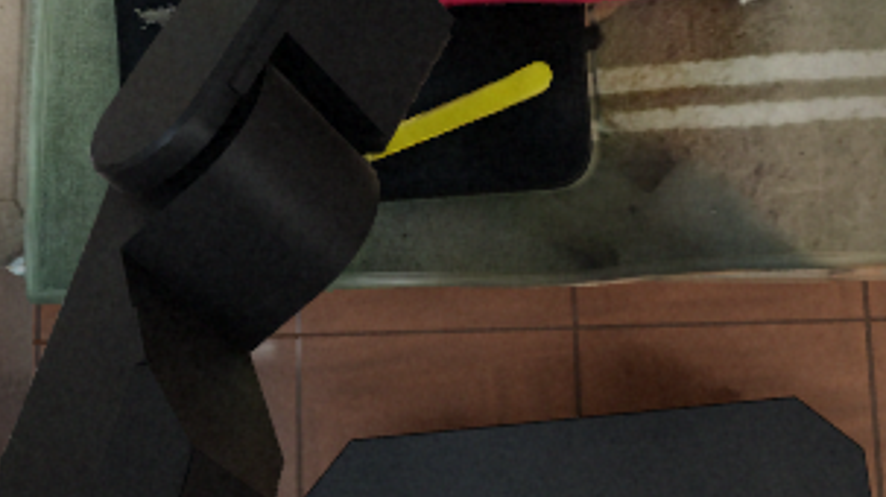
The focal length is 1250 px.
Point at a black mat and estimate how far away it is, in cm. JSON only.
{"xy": [516, 162], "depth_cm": 78.9}
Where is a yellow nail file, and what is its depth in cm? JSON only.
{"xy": [416, 133], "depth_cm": 79.6}
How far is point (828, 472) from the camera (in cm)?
131.5
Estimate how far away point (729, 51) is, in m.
0.79
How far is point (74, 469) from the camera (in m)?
0.45
